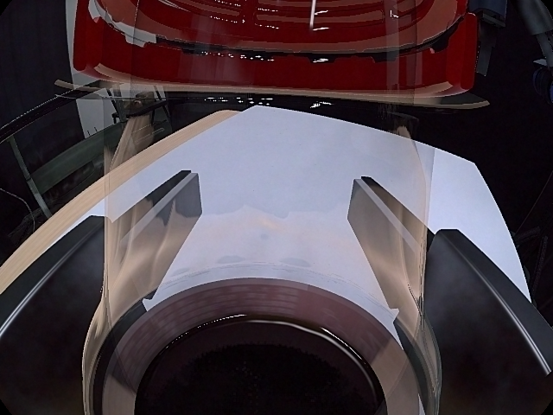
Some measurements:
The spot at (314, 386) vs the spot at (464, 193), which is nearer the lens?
spot at (314, 386)
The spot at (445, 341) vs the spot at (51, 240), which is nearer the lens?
spot at (445, 341)
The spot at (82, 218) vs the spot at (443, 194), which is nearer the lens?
spot at (82, 218)
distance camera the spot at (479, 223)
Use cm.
21.0
